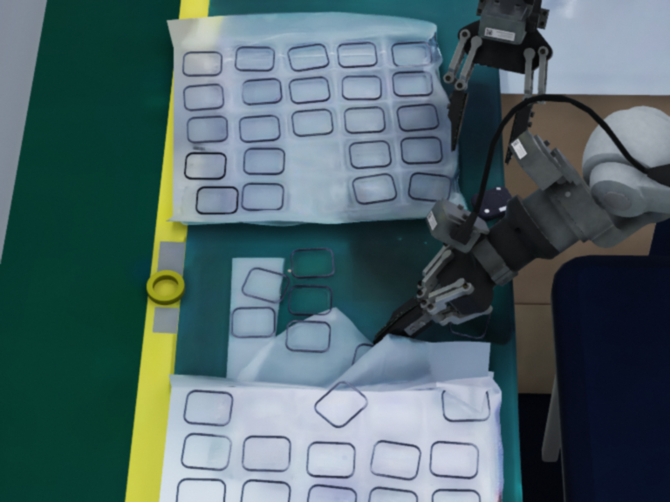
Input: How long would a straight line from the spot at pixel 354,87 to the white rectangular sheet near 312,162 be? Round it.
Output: 0.1m
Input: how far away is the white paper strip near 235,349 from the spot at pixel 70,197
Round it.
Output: 0.3m
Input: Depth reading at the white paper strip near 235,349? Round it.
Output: 1.6m
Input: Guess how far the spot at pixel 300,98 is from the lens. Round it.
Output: 1.8m
